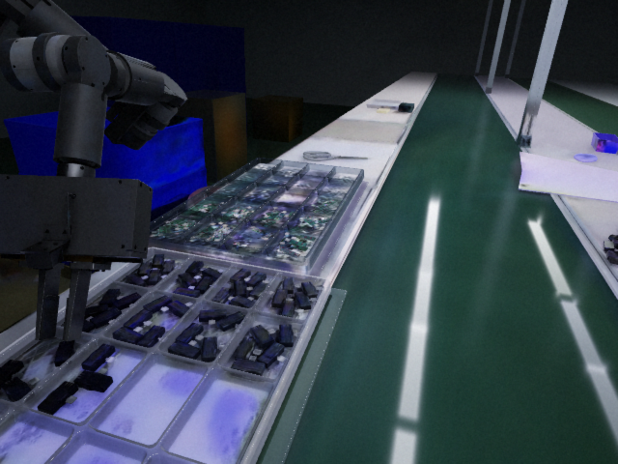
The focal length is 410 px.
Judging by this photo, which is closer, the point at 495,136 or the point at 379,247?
the point at 379,247

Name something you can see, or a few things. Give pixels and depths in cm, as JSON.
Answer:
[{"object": "scissors", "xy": [323, 155], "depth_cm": 126.9}, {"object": "flat white board", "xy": [532, 180], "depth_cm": 111.6}, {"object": "clear tray", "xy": [285, 188], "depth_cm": 89.4}]

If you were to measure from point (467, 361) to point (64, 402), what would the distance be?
1.402 ft

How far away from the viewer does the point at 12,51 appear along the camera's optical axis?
1.483ft

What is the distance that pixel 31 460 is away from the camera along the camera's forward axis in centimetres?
32.9

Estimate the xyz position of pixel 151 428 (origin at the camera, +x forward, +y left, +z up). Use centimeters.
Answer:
(35.9, 14.0, -17.4)

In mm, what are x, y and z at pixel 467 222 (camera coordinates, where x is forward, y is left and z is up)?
(853, -334, 19)

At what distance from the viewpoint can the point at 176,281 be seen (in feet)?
1.885

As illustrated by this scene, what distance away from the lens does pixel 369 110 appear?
7.101ft

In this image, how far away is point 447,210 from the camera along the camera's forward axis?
0.913 metres

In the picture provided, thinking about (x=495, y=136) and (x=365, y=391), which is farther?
(x=495, y=136)

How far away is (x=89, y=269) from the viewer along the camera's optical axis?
424mm

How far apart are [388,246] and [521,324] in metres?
0.261

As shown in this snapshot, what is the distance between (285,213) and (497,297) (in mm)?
401

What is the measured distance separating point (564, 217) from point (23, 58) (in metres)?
1.004

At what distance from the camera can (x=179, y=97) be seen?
715mm

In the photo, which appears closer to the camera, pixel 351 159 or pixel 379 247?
pixel 379 247

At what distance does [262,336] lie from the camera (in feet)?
1.519
